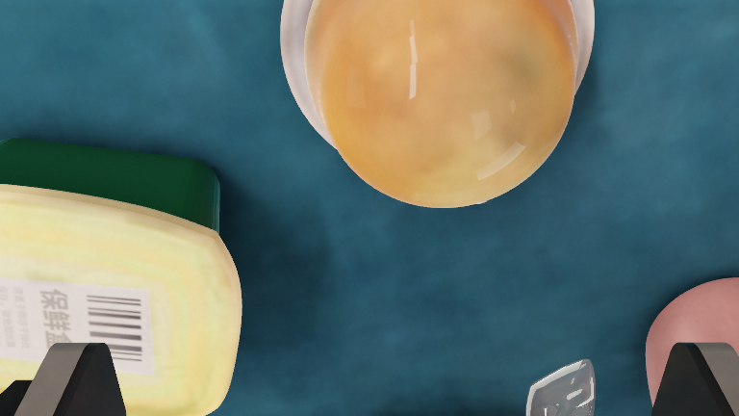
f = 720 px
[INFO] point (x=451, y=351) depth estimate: 0.272 m
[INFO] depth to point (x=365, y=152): 0.171 m
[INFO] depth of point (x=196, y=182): 0.211 m
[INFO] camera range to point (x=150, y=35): 0.207 m
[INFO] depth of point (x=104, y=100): 0.218 m
